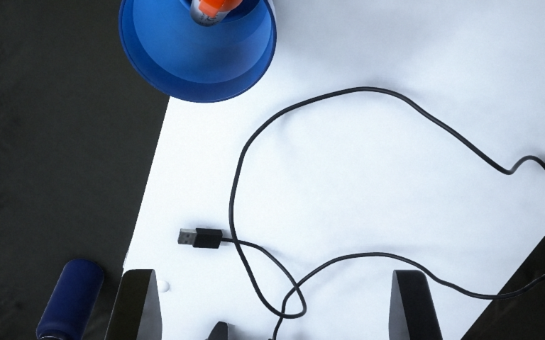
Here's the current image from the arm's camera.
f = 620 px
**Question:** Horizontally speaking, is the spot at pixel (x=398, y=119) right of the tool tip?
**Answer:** Yes

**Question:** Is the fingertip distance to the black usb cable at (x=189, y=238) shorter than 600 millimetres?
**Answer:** Yes

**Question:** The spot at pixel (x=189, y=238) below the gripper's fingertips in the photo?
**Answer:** No.

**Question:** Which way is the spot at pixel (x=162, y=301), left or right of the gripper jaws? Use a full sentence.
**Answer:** The lateral correction needed for the spot at pixel (x=162, y=301) is to the left.

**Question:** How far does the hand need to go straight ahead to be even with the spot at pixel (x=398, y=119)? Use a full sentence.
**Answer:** Depth-wise, along the approach, the spot at pixel (x=398, y=119) lies in front of the fingers by 260 millimetres.

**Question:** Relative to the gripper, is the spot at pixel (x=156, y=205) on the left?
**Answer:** Yes

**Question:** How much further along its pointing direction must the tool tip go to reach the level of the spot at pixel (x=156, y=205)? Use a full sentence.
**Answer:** The forward distance from the fingertips along the gripper's pointing direction to the spot at pixel (x=156, y=205) is 273 millimetres.

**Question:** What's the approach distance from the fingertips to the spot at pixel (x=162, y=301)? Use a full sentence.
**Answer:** The remaining forward travel before the fingers are even with the spot at pixel (x=162, y=301) is 280 millimetres.

